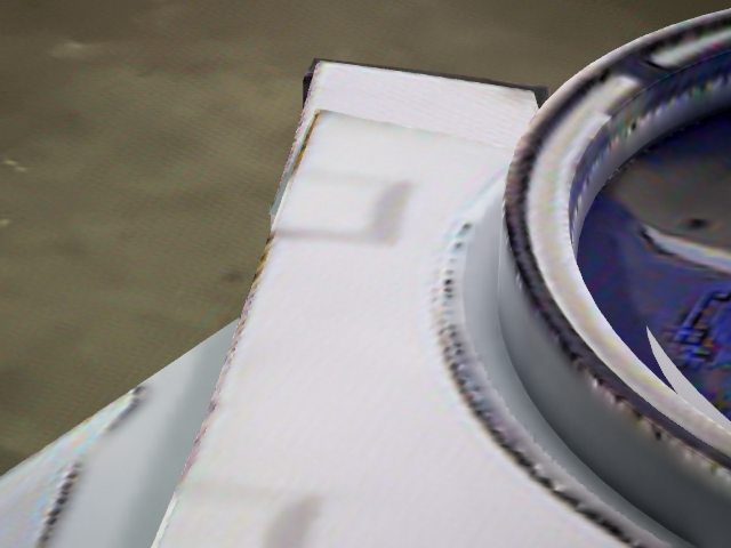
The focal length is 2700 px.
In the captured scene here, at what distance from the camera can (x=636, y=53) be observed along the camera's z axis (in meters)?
0.660

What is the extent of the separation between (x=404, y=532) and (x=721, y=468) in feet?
0.214

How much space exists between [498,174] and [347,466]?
0.423 ft

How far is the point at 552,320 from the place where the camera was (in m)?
0.561

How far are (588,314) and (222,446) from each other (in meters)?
0.082

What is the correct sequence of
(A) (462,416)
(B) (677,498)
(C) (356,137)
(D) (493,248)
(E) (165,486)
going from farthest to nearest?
(E) (165,486)
(C) (356,137)
(D) (493,248)
(A) (462,416)
(B) (677,498)

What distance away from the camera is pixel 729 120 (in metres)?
0.676

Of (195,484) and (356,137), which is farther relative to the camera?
(356,137)

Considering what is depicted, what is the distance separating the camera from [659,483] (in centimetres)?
53.6

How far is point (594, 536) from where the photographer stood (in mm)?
537

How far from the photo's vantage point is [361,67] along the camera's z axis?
825 millimetres

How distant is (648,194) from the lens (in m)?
0.647

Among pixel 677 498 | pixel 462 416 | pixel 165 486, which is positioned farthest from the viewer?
pixel 165 486

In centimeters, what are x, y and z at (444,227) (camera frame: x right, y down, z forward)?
(1.9, -1.1, 63.9)

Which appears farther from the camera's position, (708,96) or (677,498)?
(708,96)

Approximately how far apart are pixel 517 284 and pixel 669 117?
0.338ft

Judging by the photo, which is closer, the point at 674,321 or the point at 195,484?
the point at 195,484

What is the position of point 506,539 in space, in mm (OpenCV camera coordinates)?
(28, 53, 537)

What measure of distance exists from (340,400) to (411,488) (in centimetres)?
3.4

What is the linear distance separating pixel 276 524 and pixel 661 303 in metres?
0.117

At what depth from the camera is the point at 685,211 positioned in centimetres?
64.4

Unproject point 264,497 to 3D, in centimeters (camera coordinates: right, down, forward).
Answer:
(-2.1, 4.5, 55.0)

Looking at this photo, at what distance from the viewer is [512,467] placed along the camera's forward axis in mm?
557
